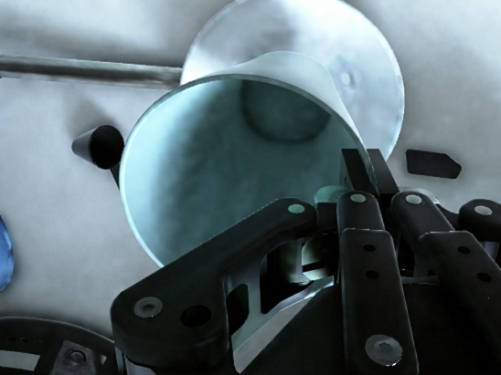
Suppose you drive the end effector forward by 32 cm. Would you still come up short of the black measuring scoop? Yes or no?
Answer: no
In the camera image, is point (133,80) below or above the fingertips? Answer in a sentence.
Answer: Point (133,80) appears above the fingertips in the camera image.
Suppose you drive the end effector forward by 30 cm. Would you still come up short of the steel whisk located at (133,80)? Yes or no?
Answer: no
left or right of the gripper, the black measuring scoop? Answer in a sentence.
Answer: Relative to my fingers, the black measuring scoop is on my left.
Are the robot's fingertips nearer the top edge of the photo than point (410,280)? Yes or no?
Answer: Yes.
